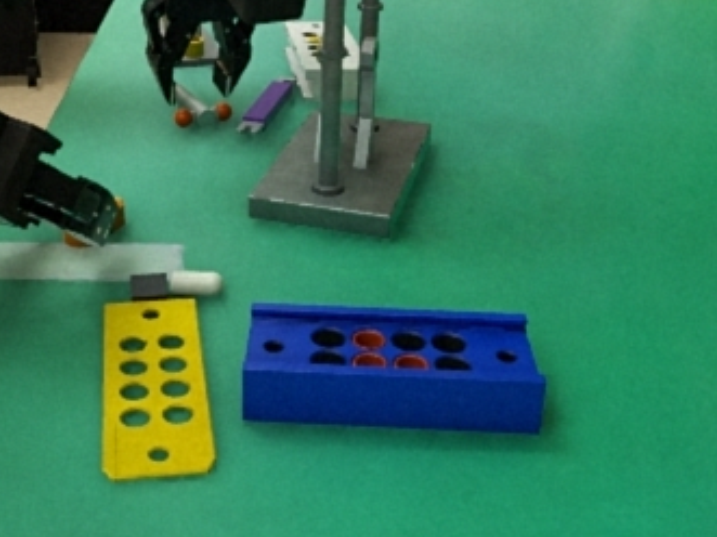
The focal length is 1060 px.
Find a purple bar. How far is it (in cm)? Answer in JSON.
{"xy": [261, 115], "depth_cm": 88.8}
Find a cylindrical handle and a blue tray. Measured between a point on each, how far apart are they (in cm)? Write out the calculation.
Cylindrical handle: pixel (206, 118), depth ≈ 89.2 cm
Blue tray: pixel (297, 386), depth ≈ 52.2 cm
Difference across the image ≈ 15.1 cm
Depth difference = 89.2 - 52.2 = 37.0 cm
Straight-line distance = √(difference across the image² + depth difference²) = √(15.1² + 37.0²) = 40.0 cm
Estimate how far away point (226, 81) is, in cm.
90.3
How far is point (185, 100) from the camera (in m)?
0.917
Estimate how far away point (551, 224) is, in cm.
74.0
